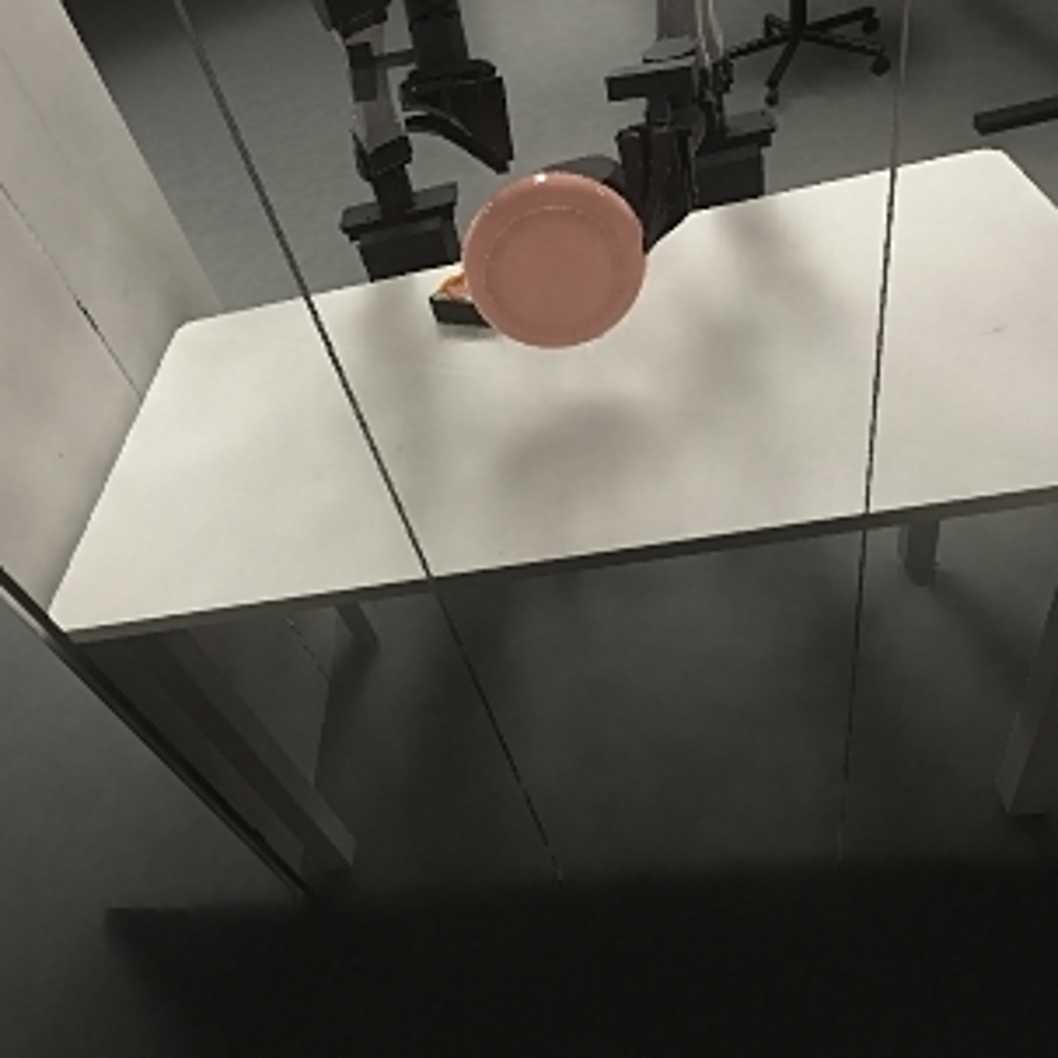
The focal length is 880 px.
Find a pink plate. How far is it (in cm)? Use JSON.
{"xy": [542, 239], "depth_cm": 90.8}
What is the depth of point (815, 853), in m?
1.31
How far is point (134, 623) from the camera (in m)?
0.96
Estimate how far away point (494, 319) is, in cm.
97.1
